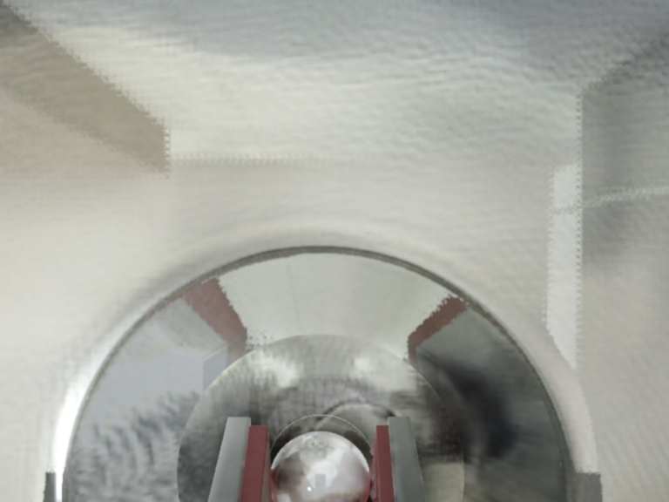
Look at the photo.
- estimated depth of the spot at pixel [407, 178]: 123 millimeters
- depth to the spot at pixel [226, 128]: 124 millimeters
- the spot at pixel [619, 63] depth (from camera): 124 millimeters
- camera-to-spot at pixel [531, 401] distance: 126 millimeters
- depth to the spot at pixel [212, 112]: 124 millimeters
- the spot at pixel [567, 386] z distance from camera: 124 millimeters
